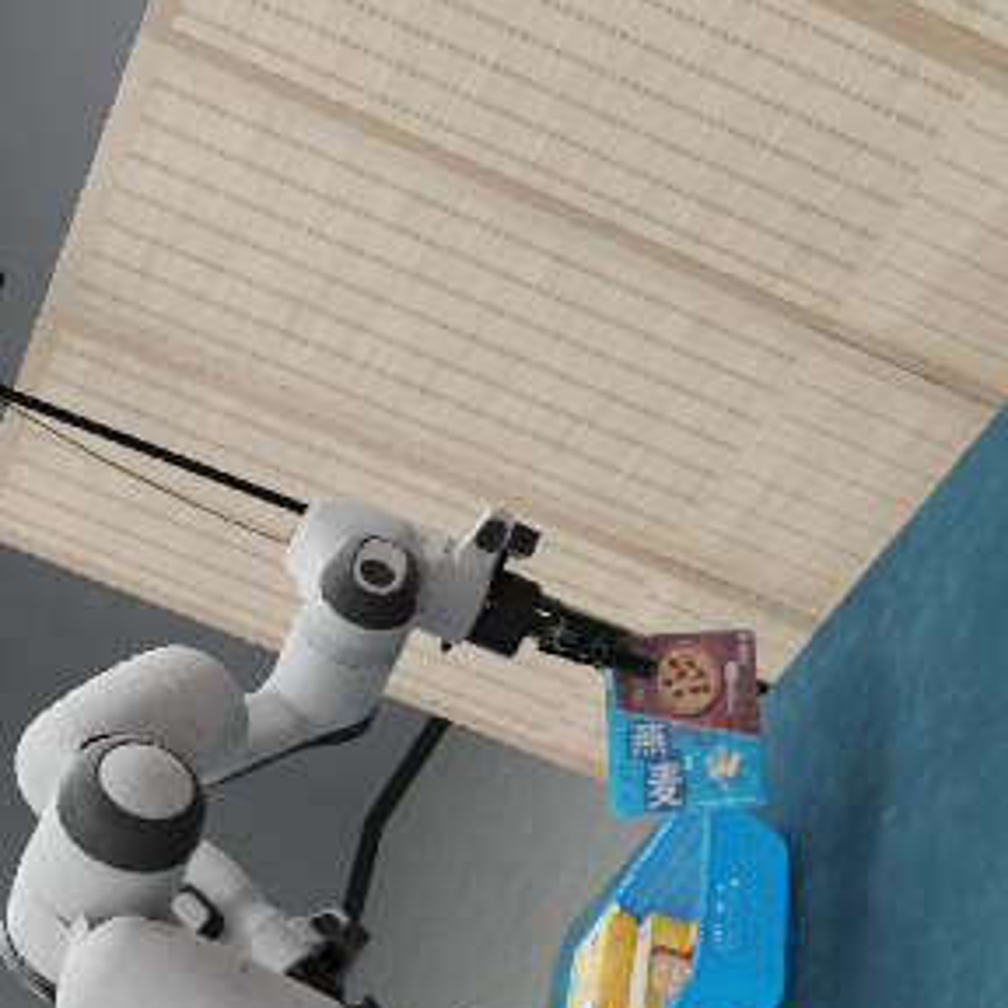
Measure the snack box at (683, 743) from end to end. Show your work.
True size ~ 16.2 cm
Edge pixels: (677, 633), (688, 811)
Size in pixels = sqrt((688 - 677)**2 + (811 - 633)**2) = 178 px
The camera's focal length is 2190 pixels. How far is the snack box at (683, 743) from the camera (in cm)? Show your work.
Distance from the camera = focal length * true size / size in pixels = 2190 * 16.2 / 178 = 199.3 cm
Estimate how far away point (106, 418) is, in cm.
308.3
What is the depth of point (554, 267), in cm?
278.8
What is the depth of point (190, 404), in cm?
303.9
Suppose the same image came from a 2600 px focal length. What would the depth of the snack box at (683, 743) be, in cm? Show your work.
Distance from the camera = focal length * true size / size in pixels = 2600 * 16.2 / 178 = 236.6 cm
